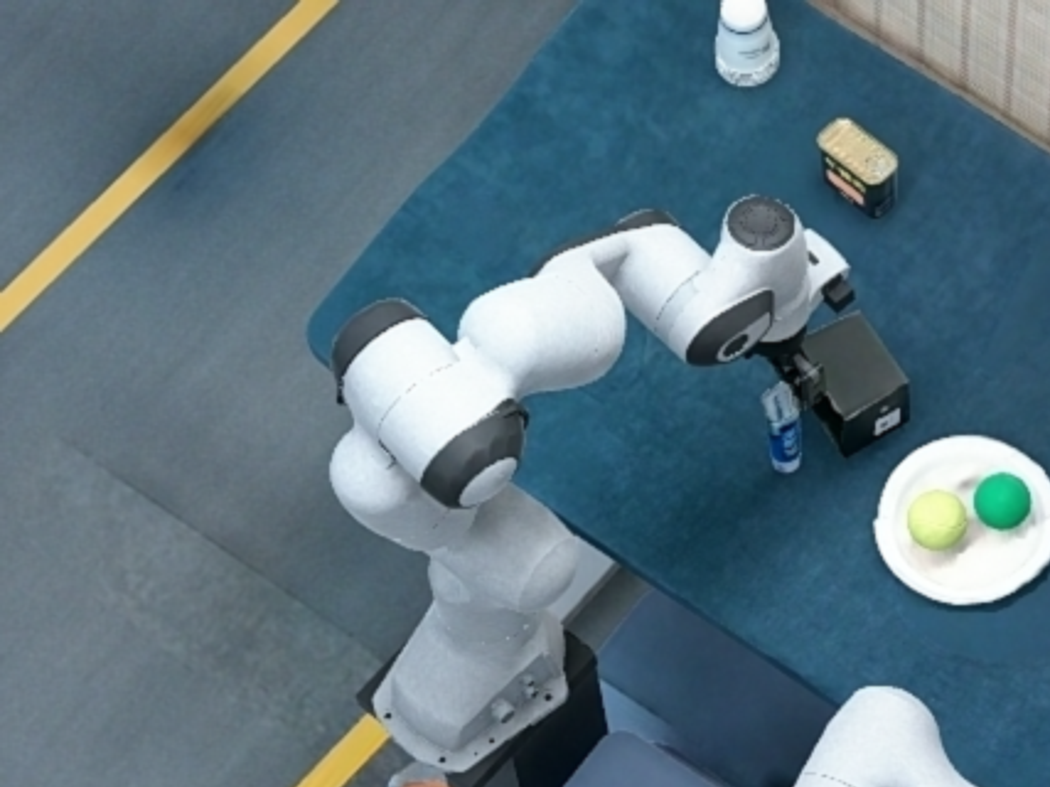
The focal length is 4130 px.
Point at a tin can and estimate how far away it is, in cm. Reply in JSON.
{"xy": [869, 161], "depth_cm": 466.8}
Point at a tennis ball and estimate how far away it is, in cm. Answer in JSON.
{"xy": [933, 515], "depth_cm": 448.2}
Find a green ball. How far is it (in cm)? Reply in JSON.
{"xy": [997, 493], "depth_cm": 449.3}
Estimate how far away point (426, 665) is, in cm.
440.0
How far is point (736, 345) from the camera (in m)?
4.149
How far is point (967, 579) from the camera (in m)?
4.517
